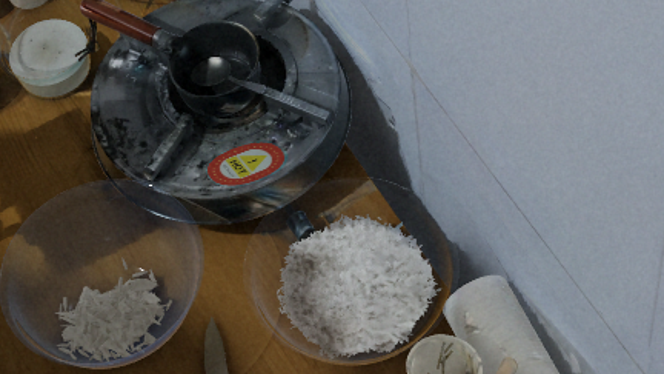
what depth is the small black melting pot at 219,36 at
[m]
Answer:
Around 1.64 metres
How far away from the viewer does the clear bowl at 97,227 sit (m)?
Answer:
Around 1.61 metres
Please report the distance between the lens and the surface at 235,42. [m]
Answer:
Around 1.64 metres
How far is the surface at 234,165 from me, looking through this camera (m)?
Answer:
Around 1.58 metres
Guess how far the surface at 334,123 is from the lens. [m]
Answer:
Around 1.60 metres
